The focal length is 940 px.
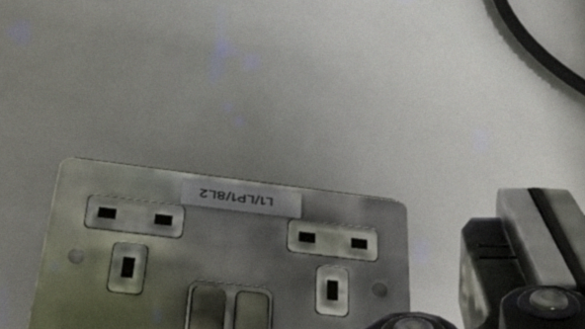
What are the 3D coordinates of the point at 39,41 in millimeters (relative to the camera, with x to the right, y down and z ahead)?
(-111, -54, 415)

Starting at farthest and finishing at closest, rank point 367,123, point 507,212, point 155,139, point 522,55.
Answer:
point 522,55
point 367,123
point 155,139
point 507,212

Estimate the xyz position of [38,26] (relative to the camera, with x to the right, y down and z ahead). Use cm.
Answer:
(-11.2, -6.1, 41.8)

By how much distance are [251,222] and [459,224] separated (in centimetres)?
9.2

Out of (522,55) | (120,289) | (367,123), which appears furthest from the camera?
(522,55)

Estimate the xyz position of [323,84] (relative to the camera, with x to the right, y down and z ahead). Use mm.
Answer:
(14, -37, 433)

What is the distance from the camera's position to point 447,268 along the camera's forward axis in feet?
1.30

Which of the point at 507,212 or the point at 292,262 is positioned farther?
the point at 292,262

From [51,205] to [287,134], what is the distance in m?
0.10

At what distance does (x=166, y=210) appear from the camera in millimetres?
382

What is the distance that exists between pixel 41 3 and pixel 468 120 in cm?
20.3

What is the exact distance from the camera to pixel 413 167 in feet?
1.38

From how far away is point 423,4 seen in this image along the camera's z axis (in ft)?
1.55

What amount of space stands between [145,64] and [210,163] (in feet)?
0.19

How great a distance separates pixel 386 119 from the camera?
0.43 m

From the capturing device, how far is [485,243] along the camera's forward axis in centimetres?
14.8

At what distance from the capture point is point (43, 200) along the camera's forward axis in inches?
14.84

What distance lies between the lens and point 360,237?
0.39 meters

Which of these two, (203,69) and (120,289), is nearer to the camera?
(120,289)

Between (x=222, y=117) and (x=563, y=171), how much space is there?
16.0 centimetres

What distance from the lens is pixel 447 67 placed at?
45.4 cm

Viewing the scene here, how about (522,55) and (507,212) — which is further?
(522,55)

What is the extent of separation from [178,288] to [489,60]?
19.7 centimetres
